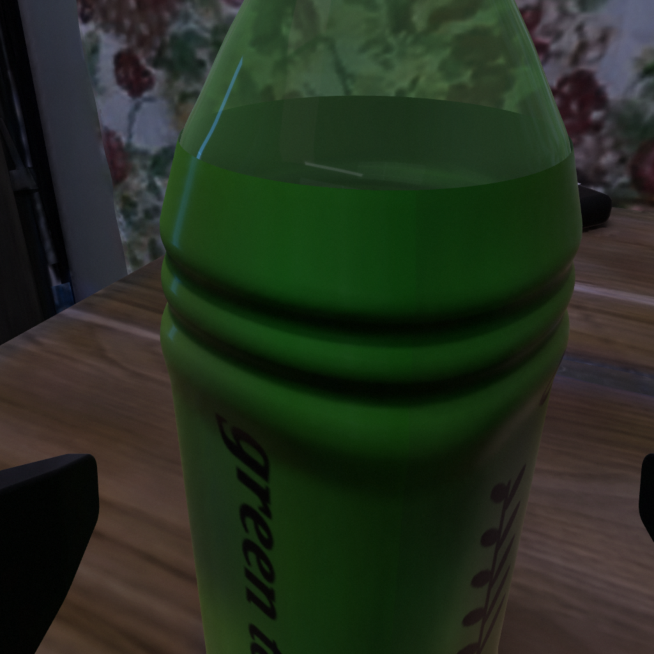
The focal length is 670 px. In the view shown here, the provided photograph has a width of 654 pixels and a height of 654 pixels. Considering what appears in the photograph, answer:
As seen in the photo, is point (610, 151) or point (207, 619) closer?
point (207, 619)

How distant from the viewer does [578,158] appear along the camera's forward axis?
0.550 metres

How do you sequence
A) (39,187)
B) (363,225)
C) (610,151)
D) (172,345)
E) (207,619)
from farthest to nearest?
(39,187) → (610,151) → (207,619) → (172,345) → (363,225)

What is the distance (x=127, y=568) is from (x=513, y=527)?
0.495ft

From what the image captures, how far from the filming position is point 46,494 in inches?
3.34

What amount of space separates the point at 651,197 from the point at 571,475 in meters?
0.362

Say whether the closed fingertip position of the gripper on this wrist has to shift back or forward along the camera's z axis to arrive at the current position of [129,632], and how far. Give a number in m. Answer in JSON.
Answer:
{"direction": "forward", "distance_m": 0.100}

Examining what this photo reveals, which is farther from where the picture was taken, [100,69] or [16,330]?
[16,330]

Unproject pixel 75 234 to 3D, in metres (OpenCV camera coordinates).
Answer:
(-0.706, -0.259, 1.864)

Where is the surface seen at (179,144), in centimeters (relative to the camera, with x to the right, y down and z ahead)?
(-2.1, -2.5, 9.3)

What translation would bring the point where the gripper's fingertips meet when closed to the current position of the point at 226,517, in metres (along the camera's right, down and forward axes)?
(-0.024, 0.007, 0.009)

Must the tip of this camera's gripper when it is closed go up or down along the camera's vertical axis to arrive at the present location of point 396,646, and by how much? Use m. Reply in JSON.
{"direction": "down", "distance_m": 0.026}

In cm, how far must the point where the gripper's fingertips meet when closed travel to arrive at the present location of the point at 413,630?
2.4

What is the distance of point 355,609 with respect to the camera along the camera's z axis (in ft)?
0.338

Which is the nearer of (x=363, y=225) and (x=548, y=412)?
(x=363, y=225)

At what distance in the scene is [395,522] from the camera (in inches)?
3.66

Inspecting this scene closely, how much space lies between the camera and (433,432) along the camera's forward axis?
0.281 feet

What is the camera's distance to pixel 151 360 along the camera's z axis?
0.339m

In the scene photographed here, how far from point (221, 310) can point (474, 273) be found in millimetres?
34

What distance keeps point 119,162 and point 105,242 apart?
1199 millimetres

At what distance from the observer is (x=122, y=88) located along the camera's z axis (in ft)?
2.149

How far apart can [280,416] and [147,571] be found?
0.527 feet

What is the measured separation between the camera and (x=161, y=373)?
12.94 inches

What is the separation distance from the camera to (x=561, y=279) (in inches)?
3.73

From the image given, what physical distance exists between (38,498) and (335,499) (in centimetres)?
3.9

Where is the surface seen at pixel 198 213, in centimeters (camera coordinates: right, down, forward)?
(-1.7, -1.5, 8.7)

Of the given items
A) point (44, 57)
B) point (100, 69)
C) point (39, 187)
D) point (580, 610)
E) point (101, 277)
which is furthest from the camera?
point (101, 277)
